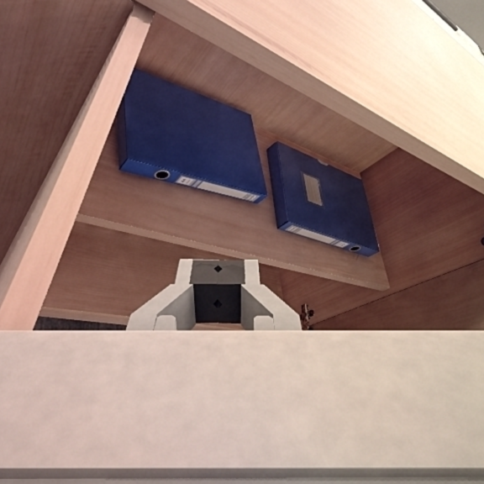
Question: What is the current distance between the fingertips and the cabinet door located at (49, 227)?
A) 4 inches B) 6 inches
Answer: A

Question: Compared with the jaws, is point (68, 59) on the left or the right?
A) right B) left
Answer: B

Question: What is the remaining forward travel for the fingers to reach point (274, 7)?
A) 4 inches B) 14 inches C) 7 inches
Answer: B

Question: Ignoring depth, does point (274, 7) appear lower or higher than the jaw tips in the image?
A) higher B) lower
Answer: A

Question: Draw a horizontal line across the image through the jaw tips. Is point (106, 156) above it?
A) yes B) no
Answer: A

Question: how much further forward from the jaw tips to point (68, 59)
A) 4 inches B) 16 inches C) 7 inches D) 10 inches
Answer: D

